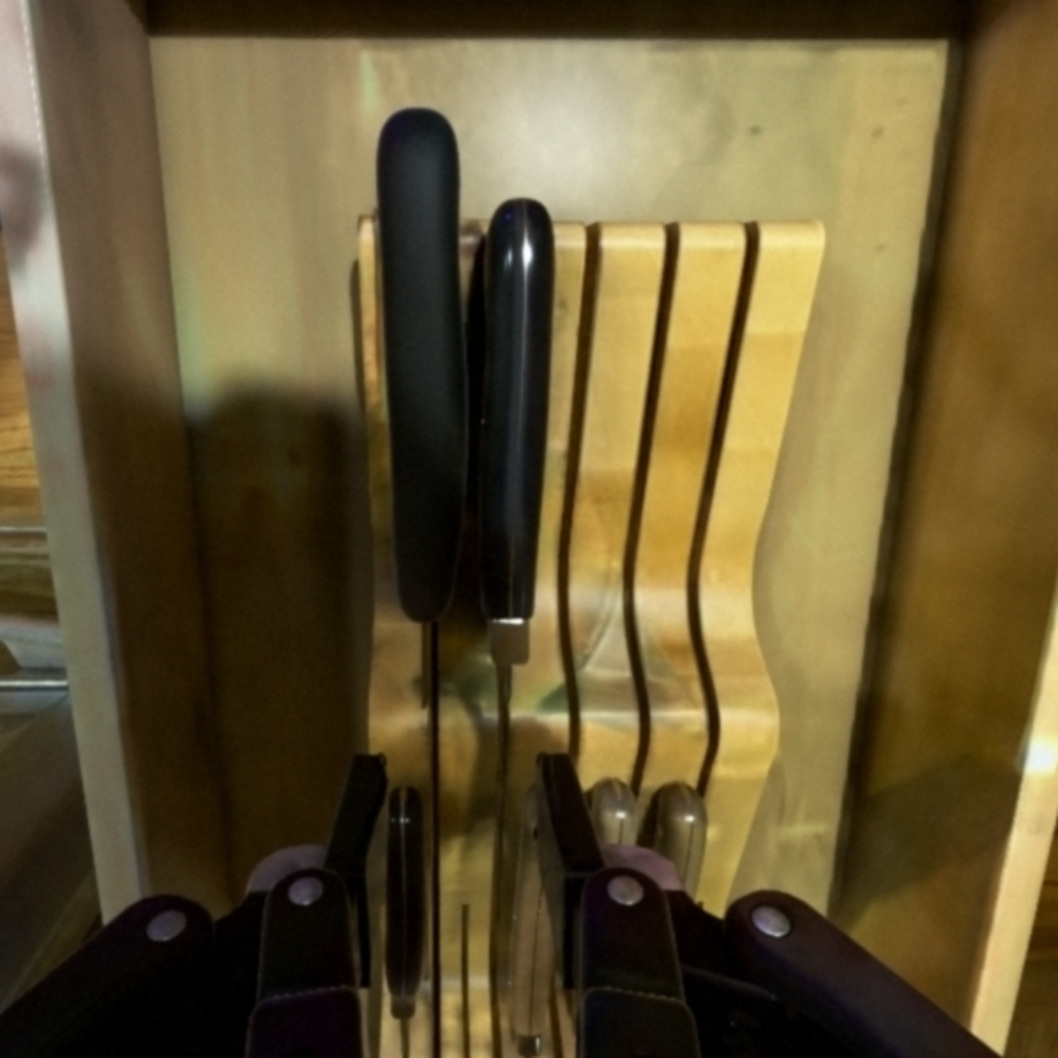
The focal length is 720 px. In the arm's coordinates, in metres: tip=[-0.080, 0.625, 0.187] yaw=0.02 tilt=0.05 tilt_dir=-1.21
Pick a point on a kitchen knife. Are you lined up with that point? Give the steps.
Kitchen knife: pixel (509, 604)
Spot straight below the gripper: (451, 599)
Gap right in the image ≈ 0.016 m
Gap up in the image ≈ 0.015 m
Image right, in the arm's axes = (cos(yaw), sin(yaw)) = (cos(0.02), sin(0.02)) = (1.000, 0.020)
Image up, in the arm's axes = (-sin(yaw), cos(yaw)) = (-0.020, 1.000)
Move = gap right × image right + gap up × image up = 0.016 × (1.000, 0.020) + 0.015 × (-0.020, 1.000) = (0.016, 0.015) m
New position = tip + move = (-0.080, 0.625) + (0.016, 0.015) = (-0.064, 0.640) m
Length of the move = √(0.016² + 0.015²) = 0.022 m
Lined up (within 0.02 m)? 0.022 ≥ 0.02, so no
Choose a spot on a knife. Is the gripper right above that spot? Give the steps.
Knife: pixel (414, 255)
Spot straight below the gripper: (451, 599)
Gap right in the image ≈ -0.011 m
Gap up in the image ≈ 0.111 m
Image right, in the arm's axes = (cos(yaw), sin(yaw)) = (cos(0.02), sin(0.02)) = (1.000, 0.020)
Image up, in the arm's axes = (-sin(yaw), cos(yaw)) = (-0.020, 1.000)
Move = gap right × image right + gap up × image up = -0.011 × (1.000, 0.020) + 0.111 × (-0.020, 1.000) = (-0.013, 0.111) m
New position = tip + move = (-0.080, 0.625) + (-0.013, 0.111) = (-0.093, 0.736) m
Length of the move = √((-0.013)² + 0.111²) = 0.112 m
Lined up (within 0.02 m)? 0.112 ≥ 0.02, so no
